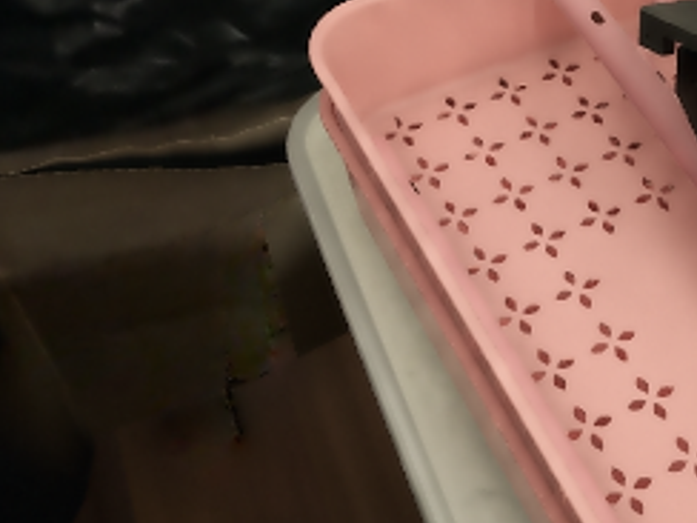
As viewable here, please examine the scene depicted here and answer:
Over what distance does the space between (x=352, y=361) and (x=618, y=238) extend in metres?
0.844

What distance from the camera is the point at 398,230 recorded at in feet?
1.651

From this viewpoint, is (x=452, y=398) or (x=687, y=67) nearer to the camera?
(x=687, y=67)

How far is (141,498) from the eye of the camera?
1.280 metres

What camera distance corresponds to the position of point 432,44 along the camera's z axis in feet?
1.870

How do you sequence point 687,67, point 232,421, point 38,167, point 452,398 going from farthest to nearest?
point 232,421 > point 38,167 > point 452,398 > point 687,67

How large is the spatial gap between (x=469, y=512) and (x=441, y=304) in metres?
0.094

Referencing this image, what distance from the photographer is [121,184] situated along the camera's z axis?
45.92 inches

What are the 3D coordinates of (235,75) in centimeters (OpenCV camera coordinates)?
(-10.4, -17.4, 108.2)

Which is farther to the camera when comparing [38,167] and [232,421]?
[232,421]

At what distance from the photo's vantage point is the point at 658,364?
1.590 ft

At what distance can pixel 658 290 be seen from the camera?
507 mm

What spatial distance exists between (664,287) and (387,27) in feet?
0.596

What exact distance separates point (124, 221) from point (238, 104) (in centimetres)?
16.1

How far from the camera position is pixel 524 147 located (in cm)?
56.4

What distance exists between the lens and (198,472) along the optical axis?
129.0 centimetres

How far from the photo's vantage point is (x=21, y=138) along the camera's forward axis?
45.56 inches

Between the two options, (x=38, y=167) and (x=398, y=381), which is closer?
(x=398, y=381)

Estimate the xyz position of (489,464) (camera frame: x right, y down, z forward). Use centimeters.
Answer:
(6.3, 9.0, 51.0)

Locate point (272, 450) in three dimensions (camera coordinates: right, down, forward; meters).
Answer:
(-0.081, 0.207, 1.296)

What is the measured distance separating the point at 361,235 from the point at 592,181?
0.404 ft

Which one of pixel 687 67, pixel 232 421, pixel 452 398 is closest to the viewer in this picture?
pixel 687 67

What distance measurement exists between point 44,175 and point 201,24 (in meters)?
0.242
